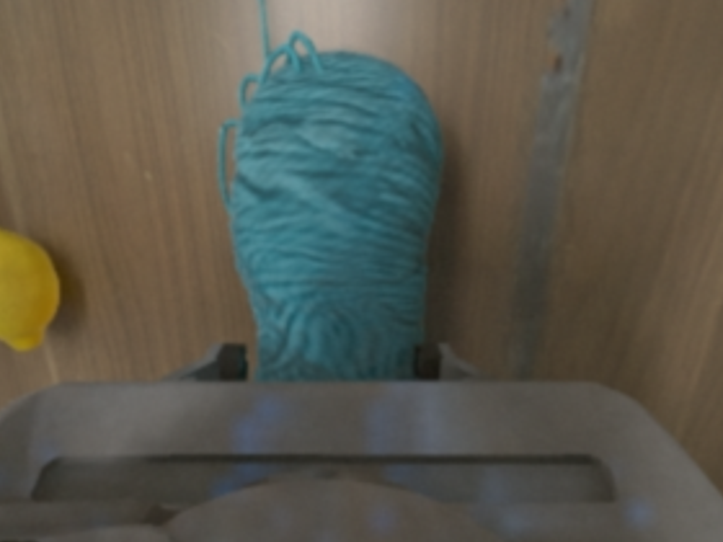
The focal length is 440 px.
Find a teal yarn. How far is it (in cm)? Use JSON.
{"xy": [342, 210], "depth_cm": 16.4}
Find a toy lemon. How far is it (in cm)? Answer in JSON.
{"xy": [24, 300], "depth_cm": 29.2}
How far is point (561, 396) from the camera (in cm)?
14.1
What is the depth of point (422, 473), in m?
0.113
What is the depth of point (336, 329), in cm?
17.6
